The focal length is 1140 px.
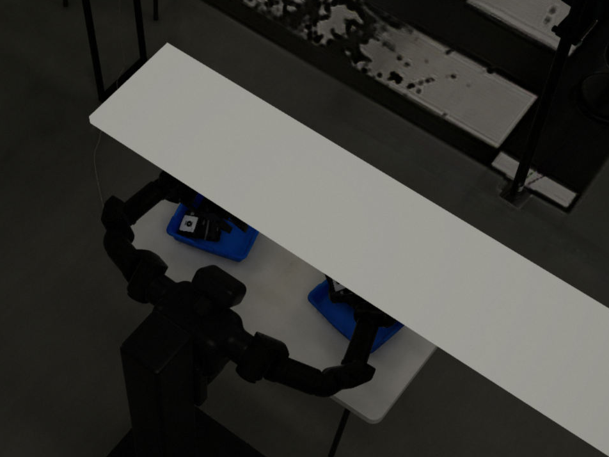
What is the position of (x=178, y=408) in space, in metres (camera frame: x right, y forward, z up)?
(-0.397, 3.586, -0.566)

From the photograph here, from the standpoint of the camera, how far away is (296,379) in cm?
350.5

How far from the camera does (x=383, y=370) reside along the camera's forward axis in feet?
13.201

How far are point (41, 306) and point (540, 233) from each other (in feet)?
7.446

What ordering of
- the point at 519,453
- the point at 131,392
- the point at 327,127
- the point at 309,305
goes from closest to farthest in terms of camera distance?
the point at 131,392, the point at 309,305, the point at 519,453, the point at 327,127

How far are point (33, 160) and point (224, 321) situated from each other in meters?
2.214

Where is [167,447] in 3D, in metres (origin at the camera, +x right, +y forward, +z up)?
(-0.447, 3.717, -0.714)

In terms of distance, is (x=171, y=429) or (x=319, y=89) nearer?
(x=171, y=429)

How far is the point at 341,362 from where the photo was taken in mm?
3668

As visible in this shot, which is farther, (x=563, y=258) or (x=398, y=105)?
(x=398, y=105)

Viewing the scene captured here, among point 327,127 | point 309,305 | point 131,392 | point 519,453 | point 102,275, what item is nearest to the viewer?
point 131,392

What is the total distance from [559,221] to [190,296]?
2.370m

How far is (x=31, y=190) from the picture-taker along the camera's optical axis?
5254 mm

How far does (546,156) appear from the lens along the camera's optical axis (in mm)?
5498

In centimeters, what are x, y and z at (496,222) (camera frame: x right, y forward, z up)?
(88.6, 528.3, 2.8)

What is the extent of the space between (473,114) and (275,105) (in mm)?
971

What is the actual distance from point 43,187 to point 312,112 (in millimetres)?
1331

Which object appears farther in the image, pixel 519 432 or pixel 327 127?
pixel 327 127

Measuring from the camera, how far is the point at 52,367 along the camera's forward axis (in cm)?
479.0

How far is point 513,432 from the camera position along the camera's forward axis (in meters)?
4.736

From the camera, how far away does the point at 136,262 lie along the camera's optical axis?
3627mm

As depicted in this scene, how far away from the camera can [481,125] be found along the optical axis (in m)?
5.580

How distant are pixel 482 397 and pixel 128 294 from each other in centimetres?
184.1
